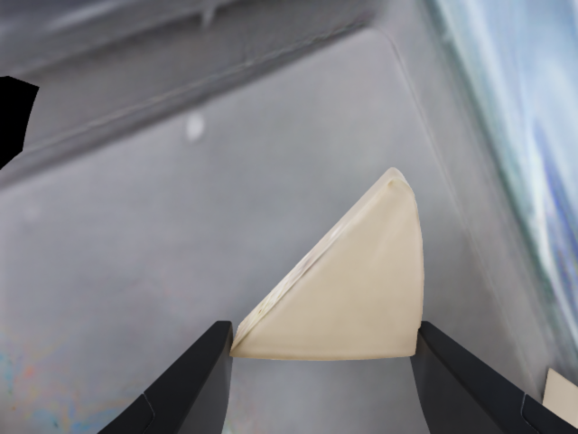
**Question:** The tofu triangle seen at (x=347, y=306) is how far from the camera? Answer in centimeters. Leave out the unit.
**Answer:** 11.0

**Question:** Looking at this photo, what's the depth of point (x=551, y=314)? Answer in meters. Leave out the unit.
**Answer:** 0.205

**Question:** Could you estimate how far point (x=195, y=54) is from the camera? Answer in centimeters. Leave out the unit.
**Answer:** 15.5

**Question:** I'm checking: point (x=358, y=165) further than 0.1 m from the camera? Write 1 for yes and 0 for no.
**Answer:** 1

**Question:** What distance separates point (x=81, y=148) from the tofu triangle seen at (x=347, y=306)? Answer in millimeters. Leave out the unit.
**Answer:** 96

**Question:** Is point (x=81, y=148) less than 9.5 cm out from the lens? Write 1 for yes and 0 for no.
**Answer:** 0

